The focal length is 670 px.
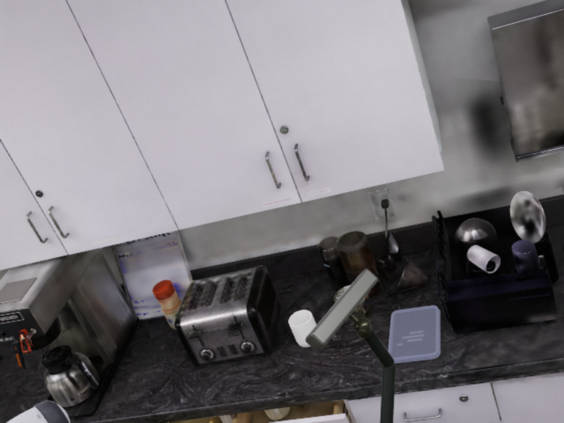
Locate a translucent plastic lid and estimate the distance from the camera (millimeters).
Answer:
(414, 332), 1974 millimeters

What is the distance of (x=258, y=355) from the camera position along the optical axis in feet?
6.996

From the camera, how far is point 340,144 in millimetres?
1803

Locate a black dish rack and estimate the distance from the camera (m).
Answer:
(484,309), 1.833 m

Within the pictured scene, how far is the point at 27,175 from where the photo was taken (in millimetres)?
2015

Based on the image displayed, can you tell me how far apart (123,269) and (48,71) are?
0.908 metres

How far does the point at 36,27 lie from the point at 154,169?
48.7 centimetres

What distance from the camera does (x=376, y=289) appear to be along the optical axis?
2.180 metres

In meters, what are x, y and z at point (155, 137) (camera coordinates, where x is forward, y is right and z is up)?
(1.881, -0.354, 0.206)

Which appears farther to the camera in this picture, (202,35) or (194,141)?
(194,141)

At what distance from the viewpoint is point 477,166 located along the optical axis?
2.137 m

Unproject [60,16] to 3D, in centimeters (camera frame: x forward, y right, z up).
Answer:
(173.4, -57.2, 50.4)

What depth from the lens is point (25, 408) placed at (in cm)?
231.7

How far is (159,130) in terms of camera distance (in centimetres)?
186.7

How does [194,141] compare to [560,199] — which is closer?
[194,141]

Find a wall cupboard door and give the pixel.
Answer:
(374, 130)

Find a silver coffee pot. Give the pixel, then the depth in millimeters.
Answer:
(65,366), 2185 millimeters

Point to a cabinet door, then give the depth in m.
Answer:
(212, 83), 1.767 m

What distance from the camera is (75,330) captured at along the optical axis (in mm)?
2353

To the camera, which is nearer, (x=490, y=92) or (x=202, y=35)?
(x=202, y=35)

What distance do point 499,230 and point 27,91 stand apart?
1499 mm

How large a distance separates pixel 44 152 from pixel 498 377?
4.649ft
